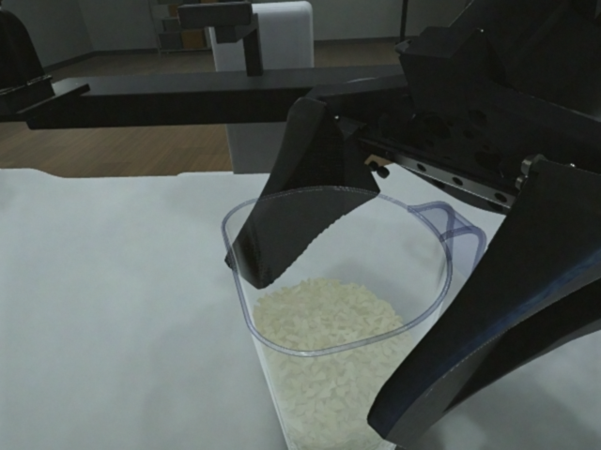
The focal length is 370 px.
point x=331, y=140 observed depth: 14.4 centimetres
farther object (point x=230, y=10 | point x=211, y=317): Point x=230, y=10
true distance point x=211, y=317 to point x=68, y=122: 52.1 centimetres
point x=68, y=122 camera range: 57.4 centimetres
